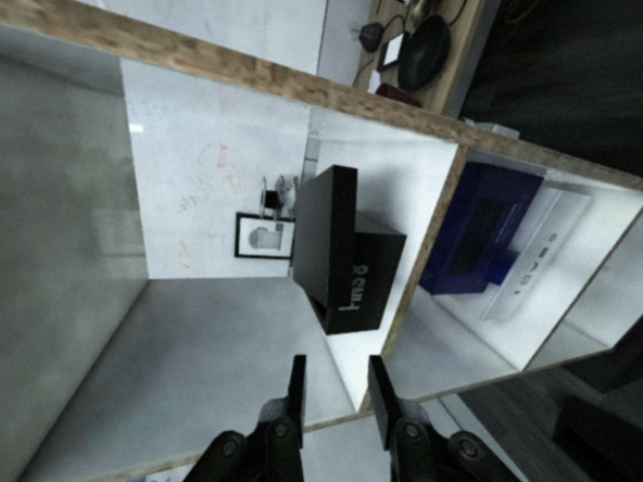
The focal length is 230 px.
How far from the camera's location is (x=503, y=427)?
1.08 metres

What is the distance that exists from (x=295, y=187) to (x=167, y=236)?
28.04 inches

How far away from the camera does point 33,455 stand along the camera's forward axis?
17.7 centimetres

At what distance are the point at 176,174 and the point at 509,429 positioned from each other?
1.96m

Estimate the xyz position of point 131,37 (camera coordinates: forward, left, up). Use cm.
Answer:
(8.7, 7.2, 7.7)

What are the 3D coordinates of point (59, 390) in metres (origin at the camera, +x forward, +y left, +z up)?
(0.203, 0.243, -0.139)

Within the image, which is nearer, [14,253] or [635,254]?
[14,253]

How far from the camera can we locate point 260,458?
0.08m

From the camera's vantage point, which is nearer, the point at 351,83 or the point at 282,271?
the point at 351,83

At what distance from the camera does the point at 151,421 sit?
0.21 metres

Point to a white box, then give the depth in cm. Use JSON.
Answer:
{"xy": [542, 223], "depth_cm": 29.1}

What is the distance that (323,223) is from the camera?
168 millimetres

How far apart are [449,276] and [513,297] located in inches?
5.31

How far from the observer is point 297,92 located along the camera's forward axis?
0.11 metres

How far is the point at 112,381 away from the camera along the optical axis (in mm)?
239

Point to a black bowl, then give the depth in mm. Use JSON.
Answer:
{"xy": [431, 47], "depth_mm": 669}

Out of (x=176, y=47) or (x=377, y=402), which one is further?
(x=377, y=402)

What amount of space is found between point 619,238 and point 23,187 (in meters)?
0.59

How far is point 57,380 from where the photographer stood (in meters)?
0.20
